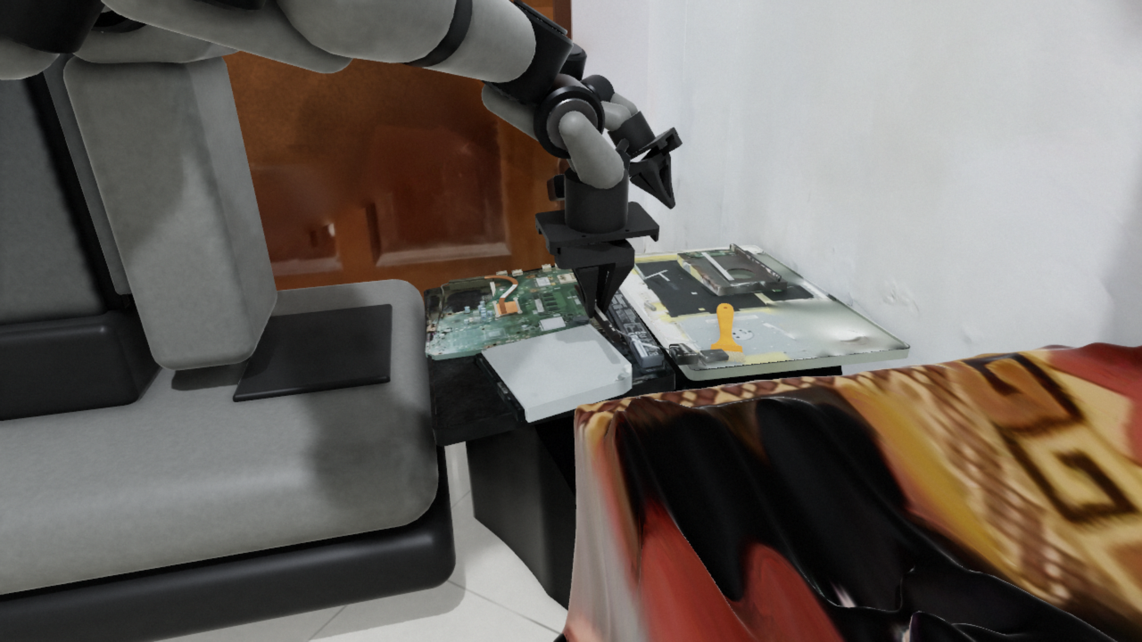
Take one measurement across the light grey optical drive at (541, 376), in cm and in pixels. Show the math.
Physical size ~ 12.7 cm
Opposite edges: (495, 388), (623, 356)
Size in the image = sqrt((623 - 495)**2 + (388 - 356)**2) = 132 px
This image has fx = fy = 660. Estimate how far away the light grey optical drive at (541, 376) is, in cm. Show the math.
Distance = focal length * physical size / size in the image = 660 * 12.7 / 132 = 63.5 cm
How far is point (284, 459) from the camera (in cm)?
55.8
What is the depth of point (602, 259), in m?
0.589
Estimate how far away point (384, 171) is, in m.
1.109
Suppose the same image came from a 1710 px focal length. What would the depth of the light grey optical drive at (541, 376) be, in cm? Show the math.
Distance = focal length * physical size / size in the image = 1710 * 12.7 / 132 = 164.5 cm
